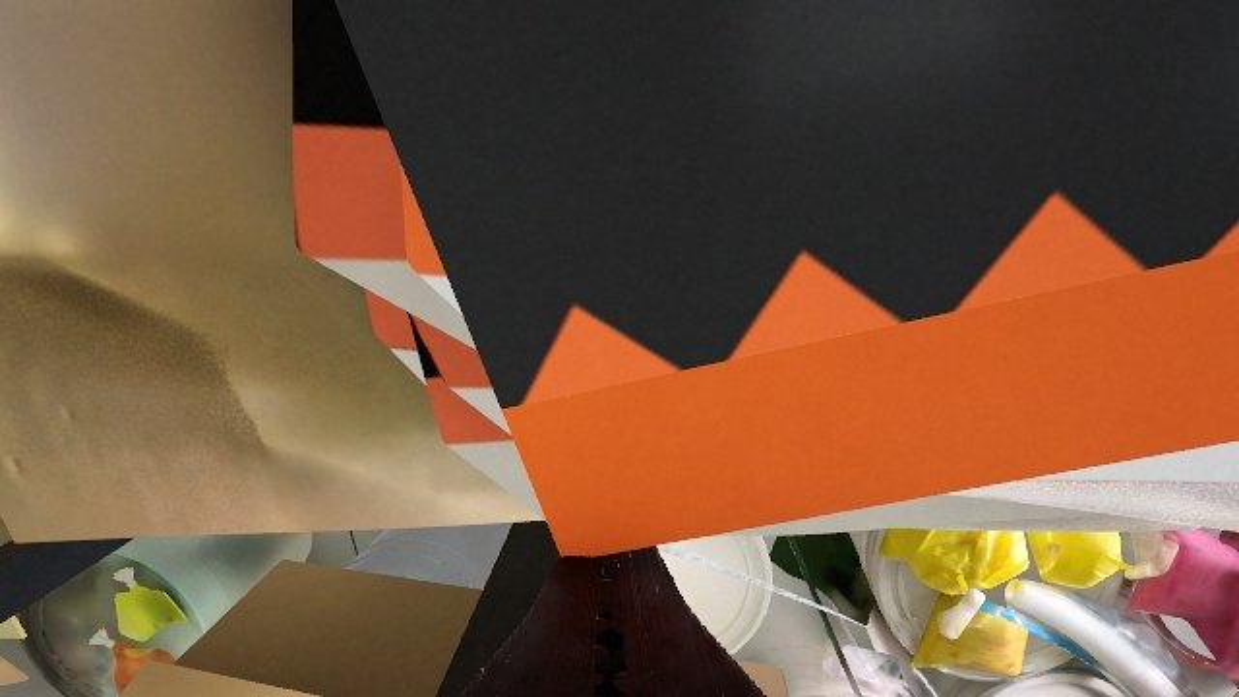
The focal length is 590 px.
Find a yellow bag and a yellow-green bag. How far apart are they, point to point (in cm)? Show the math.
Yellow bag: at (1094, 558), depth ≈ 73.3 cm
Yellow-green bag: at (146, 614), depth ≈ 91.9 cm
Difference in the image plane ≈ 133.6 cm
Depth difference = 91.9 - 73.3 = 18.6 cm
Straight-line distance = √(difference in the image plane² + depth difference²) = √(133.6² + 18.6²) = 134.9 cm
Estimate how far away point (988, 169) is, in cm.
5.2
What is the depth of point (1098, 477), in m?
0.129
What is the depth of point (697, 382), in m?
0.062
